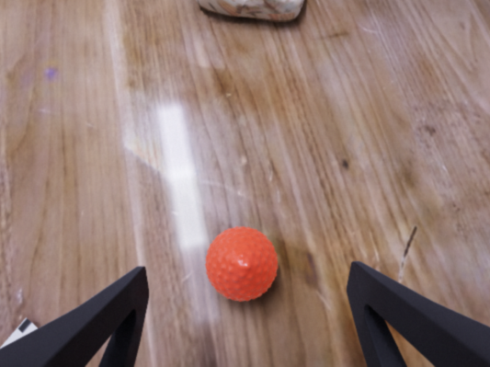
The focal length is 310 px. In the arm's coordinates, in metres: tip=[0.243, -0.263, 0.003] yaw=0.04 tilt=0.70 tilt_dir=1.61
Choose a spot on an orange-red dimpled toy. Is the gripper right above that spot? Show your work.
Orange-red dimpled toy: at (232, 276)
Spot straight below the gripper: (244, 275)
Error right in the picture ≈ -0.006 m
Error up in the picture ≈ 0.000 m
Picture right, in the arm's axes = (cos(yaw), sin(yaw)) = (cos(0.04), sin(0.04)) = (0.999, 0.040)
Picture up, in the arm's axes = (-sin(yaw), cos(yaw)) = (-0.040, 0.999)
Move = error right × picture right + error up × picture up = -0.006 × (0.999, 0.040) + 0.000 × (-0.040, 0.999) = (-0.006, 0.000) m
New position = tip + move = (0.243, -0.263) + (-0.006, 0.000) = (0.237, -0.263) m
Length of the move = √((-0.006)² + 0.000²) = 0.006 m
Lined up (within 0.02 m)? 0.006 < 0.02, so yes
